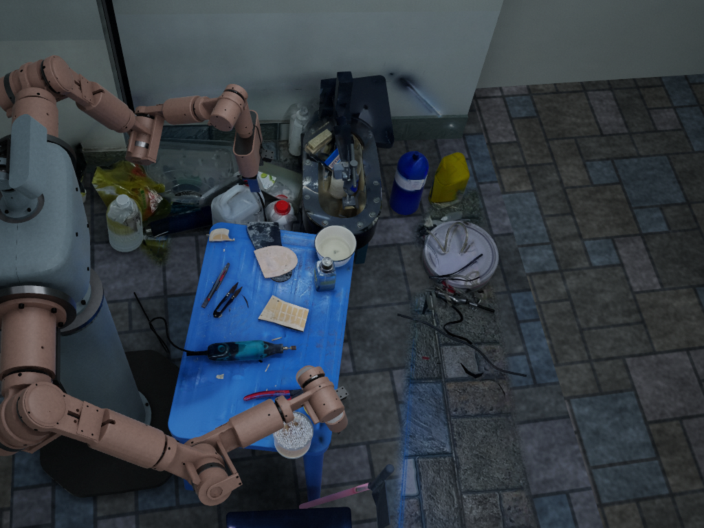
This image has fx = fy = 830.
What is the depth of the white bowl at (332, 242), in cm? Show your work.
Real span ≈ 11.7 cm
Edges: (315, 236), (353, 253)
Apparent span = √((353 - 315)² + (253 - 236)²) = 42 px
Distance from the camera = focal length × real span / apparent span = 830 × 11.7 / 42 = 231.2 cm
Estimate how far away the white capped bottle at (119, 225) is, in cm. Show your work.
Real span ≈ 11.6 cm
Edges: (107, 227), (142, 223)
Apparent span = √((142 - 107)² + (227 - 223)²) = 35 px
Distance from the camera = focal length × real span / apparent span = 830 × 11.6 / 35 = 275.1 cm
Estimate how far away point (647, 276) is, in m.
3.030
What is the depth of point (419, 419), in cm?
267.3
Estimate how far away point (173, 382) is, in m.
2.616
